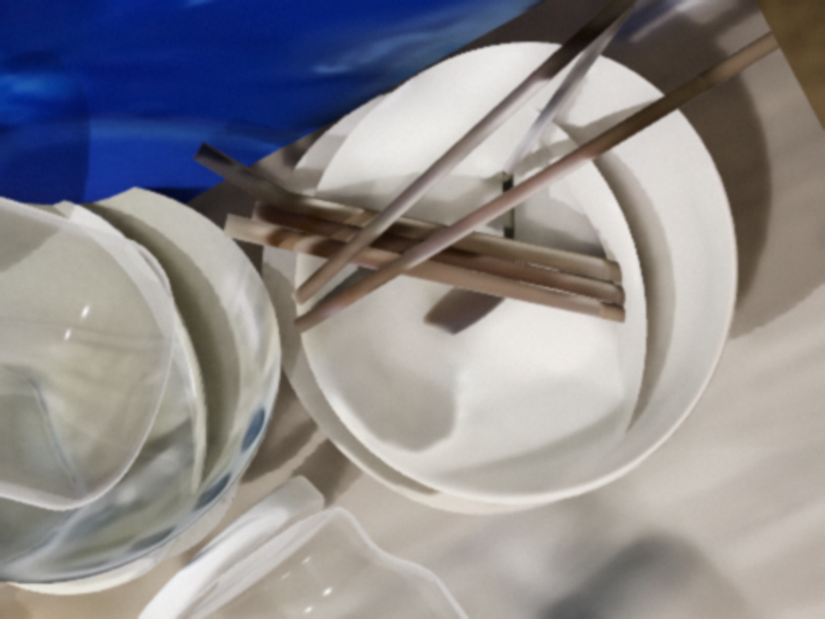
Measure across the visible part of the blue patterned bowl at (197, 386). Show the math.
Actual size ≈ 6.6 cm
Edges: (181, 315), (203, 475)
Size in the image = √((203 - 181)² + (475 - 315)²) = 162 px
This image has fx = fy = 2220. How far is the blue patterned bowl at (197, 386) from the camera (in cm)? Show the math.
Distance = focal length × actual size / size in the image = 2220 × 6.6 / 162 = 90.4 cm
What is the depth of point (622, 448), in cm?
85.3
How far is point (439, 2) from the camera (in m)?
0.874
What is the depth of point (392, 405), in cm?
89.3
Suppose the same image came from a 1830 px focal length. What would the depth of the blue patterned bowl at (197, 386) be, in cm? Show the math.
Distance = focal length × actual size / size in the image = 1830 × 6.6 / 162 = 74.6 cm
